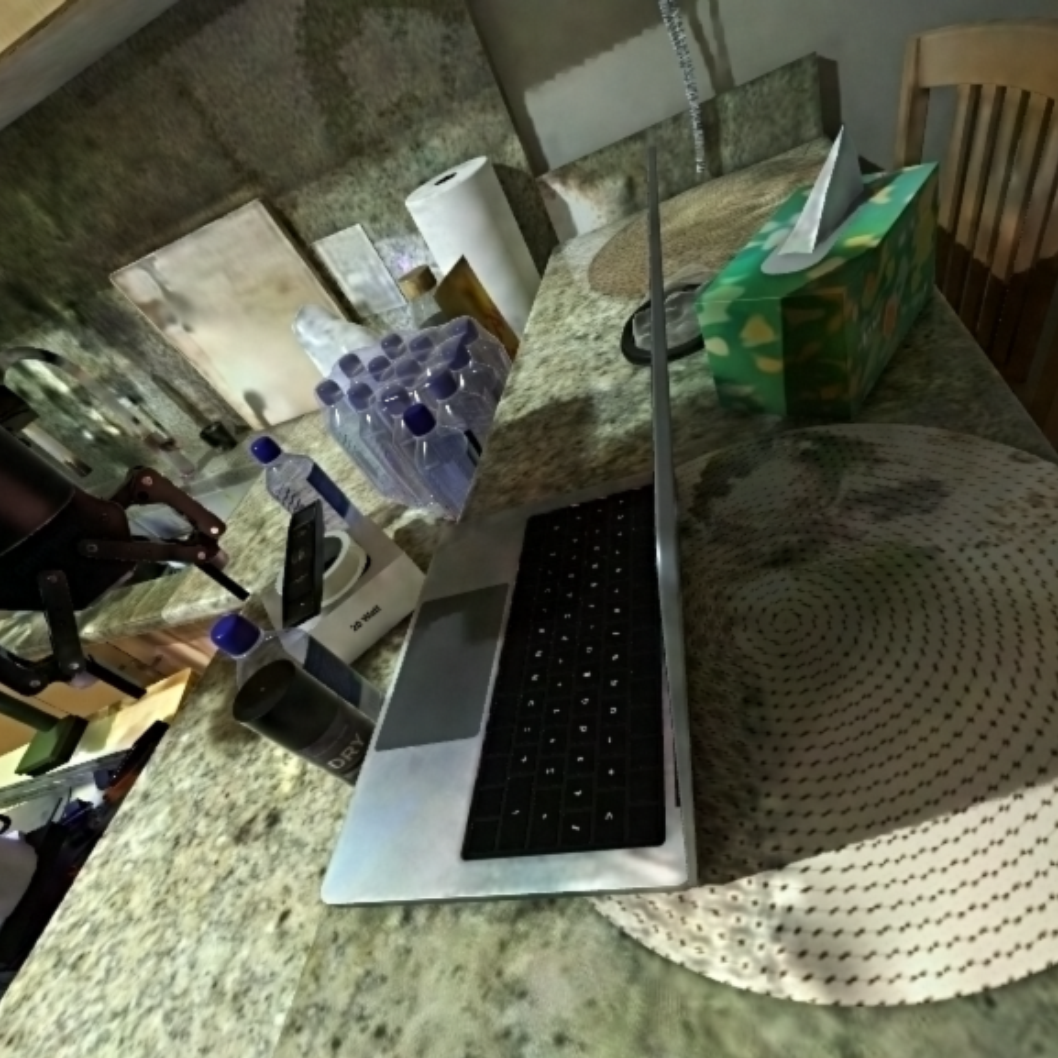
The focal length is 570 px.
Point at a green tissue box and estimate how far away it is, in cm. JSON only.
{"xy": [860, 248], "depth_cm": 40.2}
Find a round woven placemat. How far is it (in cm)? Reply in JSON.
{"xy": [914, 725], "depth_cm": 28.2}
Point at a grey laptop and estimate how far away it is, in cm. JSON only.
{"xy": [516, 640], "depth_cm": 40.2}
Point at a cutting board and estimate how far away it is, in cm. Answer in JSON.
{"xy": [193, 294], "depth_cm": 110.8}
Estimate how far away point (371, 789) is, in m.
0.364
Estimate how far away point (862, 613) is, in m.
0.331
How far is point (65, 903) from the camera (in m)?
0.590
